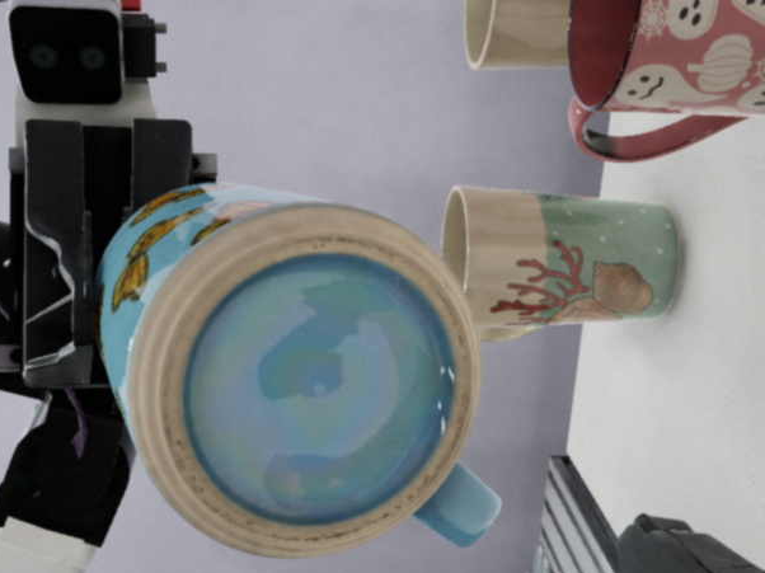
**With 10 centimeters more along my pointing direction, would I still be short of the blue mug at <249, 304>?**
no

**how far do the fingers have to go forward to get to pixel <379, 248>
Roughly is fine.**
9 centimeters

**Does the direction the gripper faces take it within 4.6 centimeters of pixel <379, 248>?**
yes

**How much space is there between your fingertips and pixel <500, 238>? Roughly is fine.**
44 centimeters

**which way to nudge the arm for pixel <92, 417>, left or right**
left

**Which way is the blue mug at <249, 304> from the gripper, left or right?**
left

